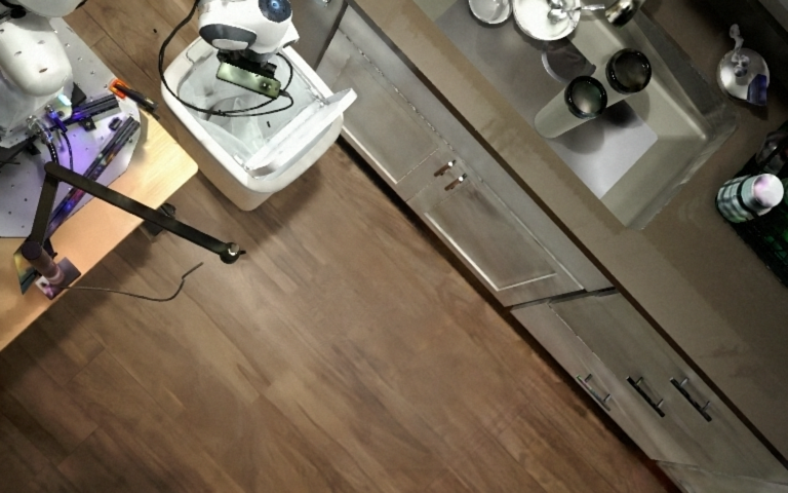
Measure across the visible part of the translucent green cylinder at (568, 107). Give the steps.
Physical size ≈ 8.5 cm
Edges: (557, 95), (583, 122)
Size in the image = sqrt((583 - 557)^2 + (122 - 95)^2) = 37 px
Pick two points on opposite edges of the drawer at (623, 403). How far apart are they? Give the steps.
Physical size ≈ 60.8 cm
Edges: (528, 303), (681, 463)
Size in the image = sqrt((681 - 528)^2 + (463 - 303)^2) = 221 px
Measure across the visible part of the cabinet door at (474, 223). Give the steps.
Physical size ≈ 41.0 cm
Edges: (434, 180), (544, 297)
Size in the image = sqrt((544 - 434)^2 + (297 - 180)^2) = 161 px
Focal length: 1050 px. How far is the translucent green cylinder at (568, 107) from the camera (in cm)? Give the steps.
Depth = focal length * physical size / size in the image = 1050 * 8.5 / 37 = 241.2 cm
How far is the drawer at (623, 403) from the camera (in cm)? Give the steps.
Depth = focal length * physical size / size in the image = 1050 * 60.8 / 221 = 288.9 cm
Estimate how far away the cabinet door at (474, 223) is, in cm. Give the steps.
Depth = focal length * physical size / size in the image = 1050 * 41.0 / 161 = 267.4 cm
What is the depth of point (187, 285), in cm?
293.5
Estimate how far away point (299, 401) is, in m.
2.958
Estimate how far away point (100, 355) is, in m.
2.862
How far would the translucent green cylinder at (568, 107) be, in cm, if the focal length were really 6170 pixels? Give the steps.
Depth = focal length * physical size / size in the image = 6170 * 8.5 / 37 = 1417.4 cm
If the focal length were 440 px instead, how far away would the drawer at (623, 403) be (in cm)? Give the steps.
Depth = focal length * physical size / size in the image = 440 * 60.8 / 221 = 121.0 cm
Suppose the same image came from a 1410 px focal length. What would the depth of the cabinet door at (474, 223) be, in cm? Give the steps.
Depth = focal length * physical size / size in the image = 1410 * 41.0 / 161 = 359.1 cm
